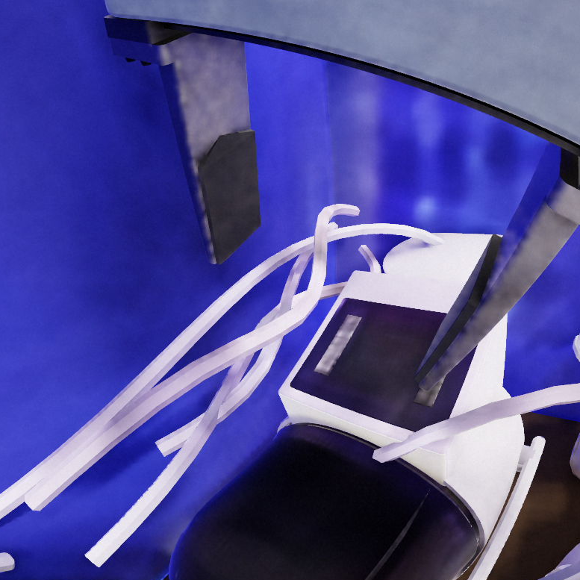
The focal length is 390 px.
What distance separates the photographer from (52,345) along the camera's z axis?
117 millimetres

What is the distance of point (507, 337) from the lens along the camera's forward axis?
27.1cm

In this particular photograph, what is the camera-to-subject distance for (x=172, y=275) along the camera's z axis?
16.1 cm

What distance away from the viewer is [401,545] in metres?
0.126

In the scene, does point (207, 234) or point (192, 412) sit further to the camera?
point (192, 412)

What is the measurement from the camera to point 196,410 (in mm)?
200

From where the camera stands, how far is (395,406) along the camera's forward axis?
0.152 meters

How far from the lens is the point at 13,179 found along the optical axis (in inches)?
3.56

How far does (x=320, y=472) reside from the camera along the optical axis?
14.7 cm

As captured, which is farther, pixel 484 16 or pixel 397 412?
pixel 397 412

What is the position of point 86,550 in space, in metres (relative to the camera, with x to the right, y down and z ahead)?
(-0.094, 0.135, 0.146)

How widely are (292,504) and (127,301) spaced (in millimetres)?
102

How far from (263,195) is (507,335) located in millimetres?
213

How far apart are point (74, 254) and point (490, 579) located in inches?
11.72

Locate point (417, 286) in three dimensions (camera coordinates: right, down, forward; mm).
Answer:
(64, -1, 188)

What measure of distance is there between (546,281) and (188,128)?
0.250 metres

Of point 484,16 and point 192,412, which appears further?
point 192,412

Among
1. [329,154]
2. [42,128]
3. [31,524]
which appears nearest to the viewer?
[42,128]

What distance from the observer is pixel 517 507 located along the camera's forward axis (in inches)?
5.91

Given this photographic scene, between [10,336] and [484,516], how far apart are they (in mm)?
196

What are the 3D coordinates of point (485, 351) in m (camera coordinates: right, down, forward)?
(0.081, 0.028, 0.147)

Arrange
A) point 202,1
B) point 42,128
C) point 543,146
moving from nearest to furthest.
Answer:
point 202,1, point 42,128, point 543,146

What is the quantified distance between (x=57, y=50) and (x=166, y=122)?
0.054m
